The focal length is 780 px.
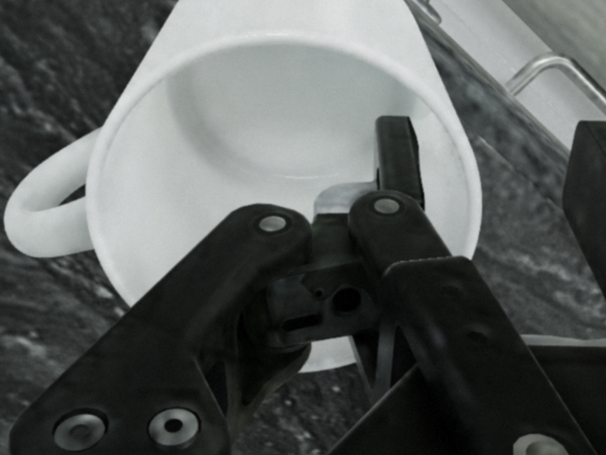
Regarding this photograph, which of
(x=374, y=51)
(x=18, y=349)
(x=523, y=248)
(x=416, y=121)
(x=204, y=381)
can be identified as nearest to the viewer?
(x=204, y=381)

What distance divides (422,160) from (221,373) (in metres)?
0.110

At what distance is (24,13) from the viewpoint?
0.734ft

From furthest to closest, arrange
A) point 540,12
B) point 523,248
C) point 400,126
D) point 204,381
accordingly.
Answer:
point 540,12 → point 523,248 → point 400,126 → point 204,381

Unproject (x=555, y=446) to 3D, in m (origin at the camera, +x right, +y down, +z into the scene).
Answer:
(0.025, 0.021, 0.076)

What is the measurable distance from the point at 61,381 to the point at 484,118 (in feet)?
0.589

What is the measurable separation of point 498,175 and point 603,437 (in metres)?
0.171

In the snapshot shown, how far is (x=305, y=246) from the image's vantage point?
119 millimetres

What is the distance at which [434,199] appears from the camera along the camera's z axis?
18.4cm

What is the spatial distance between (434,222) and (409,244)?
66 mm

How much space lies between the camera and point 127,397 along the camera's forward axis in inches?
3.45

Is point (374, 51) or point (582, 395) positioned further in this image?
point (374, 51)

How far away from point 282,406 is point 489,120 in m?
0.137

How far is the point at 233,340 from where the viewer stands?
10.8 cm

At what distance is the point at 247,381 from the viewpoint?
0.123 m

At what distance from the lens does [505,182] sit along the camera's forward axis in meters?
0.250

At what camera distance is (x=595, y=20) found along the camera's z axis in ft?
3.606

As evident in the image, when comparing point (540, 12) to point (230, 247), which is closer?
point (230, 247)

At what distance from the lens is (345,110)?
9.06 inches

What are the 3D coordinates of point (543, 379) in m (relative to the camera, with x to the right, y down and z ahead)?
(0.026, 0.017, 0.085)

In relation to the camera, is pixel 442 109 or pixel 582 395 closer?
pixel 582 395

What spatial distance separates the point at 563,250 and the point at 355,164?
0.082 metres

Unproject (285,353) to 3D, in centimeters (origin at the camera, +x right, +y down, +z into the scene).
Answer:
(-0.3, 2.1, 12.9)
